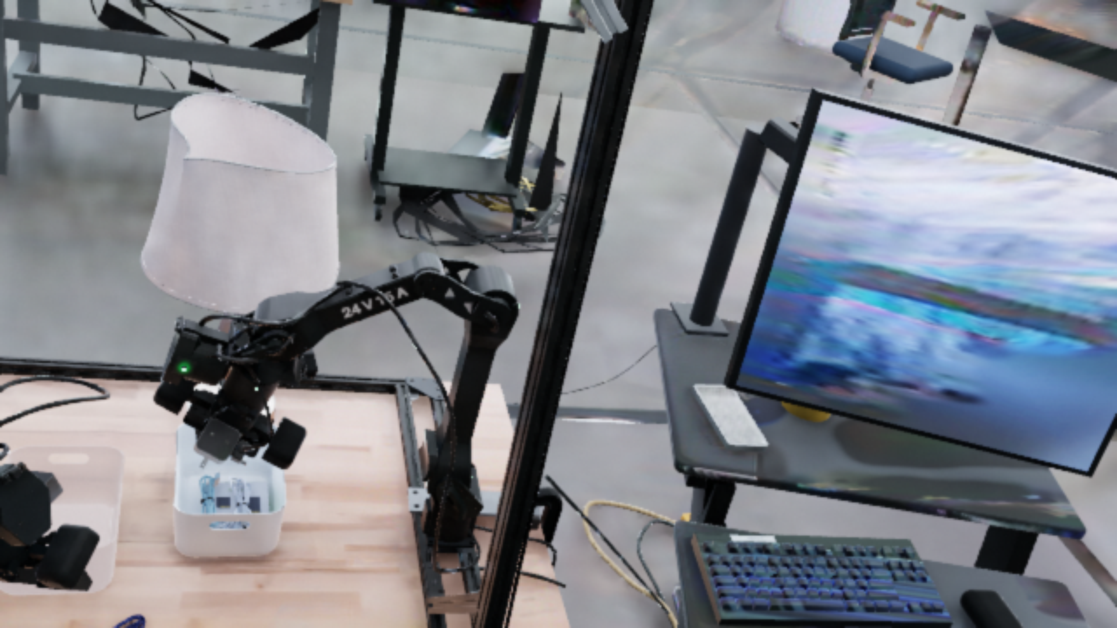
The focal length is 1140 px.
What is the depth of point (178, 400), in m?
1.378
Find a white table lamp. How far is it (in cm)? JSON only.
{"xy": [226, 154], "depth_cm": 161.2}
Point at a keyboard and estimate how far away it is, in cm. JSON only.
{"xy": [744, 597], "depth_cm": 147.5}
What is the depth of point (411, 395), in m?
1.845
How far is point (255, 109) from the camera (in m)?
1.567
